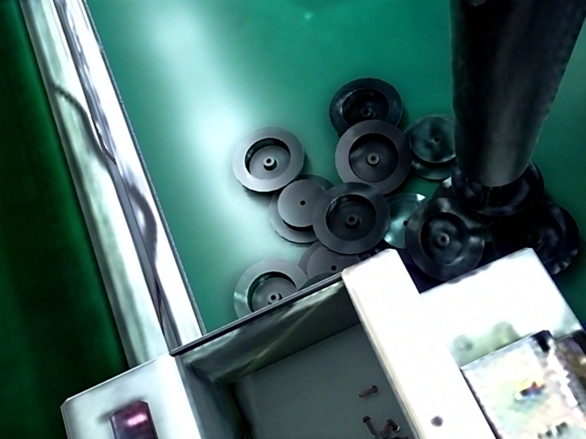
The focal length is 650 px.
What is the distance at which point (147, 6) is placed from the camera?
449 mm

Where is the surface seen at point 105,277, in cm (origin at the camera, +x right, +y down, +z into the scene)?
(-10.7, 3.3, 37.3)

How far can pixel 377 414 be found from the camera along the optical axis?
9.64 inches

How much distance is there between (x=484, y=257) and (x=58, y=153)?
271 mm

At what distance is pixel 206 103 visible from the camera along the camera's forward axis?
1.340 ft

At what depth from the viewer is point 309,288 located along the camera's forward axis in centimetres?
20.3

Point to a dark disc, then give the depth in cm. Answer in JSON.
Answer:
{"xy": [432, 247], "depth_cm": 33.0}

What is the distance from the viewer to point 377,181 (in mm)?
363

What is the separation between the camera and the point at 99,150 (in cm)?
40.7

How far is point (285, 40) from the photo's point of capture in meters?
0.41

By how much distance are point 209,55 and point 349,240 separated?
0.17 m

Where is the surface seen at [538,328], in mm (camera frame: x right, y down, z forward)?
(94, 42, 249)

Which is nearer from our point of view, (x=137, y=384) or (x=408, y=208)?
(x=137, y=384)

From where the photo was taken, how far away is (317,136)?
384 millimetres

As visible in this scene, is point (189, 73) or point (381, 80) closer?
point (381, 80)

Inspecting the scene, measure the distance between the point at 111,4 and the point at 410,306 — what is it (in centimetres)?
35.5

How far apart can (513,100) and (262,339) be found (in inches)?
4.32

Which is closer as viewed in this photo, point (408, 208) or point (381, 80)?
point (408, 208)
